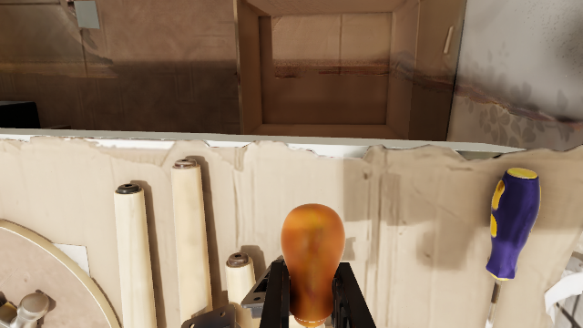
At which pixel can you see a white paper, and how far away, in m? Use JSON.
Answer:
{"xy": [78, 253], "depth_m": 0.341}

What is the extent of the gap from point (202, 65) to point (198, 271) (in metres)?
0.929

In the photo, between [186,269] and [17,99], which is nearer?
[186,269]

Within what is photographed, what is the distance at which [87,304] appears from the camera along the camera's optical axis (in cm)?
34.4

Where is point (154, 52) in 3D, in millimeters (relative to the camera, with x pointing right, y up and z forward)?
(-440, 358, 1119)

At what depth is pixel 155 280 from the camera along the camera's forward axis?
33.9cm

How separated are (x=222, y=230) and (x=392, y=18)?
901mm

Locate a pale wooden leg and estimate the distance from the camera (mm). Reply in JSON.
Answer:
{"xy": [125, 209], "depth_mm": 294}

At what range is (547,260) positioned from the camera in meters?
0.268

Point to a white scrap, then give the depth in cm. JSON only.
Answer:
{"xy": [565, 288], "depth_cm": 26.9}

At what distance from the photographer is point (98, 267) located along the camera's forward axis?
344 mm

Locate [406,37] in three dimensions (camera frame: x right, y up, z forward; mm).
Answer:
(271, 297, 821)

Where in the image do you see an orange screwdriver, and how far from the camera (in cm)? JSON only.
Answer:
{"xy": [301, 239], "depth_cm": 15.2}

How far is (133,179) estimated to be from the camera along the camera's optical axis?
12.32 inches

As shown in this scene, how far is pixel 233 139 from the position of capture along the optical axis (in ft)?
0.988

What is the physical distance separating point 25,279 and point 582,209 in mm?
491

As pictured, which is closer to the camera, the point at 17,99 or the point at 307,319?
the point at 307,319

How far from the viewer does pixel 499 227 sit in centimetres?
24.8

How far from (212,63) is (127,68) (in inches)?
11.45

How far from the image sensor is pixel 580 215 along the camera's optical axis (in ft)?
0.838

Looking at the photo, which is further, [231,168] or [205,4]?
[205,4]
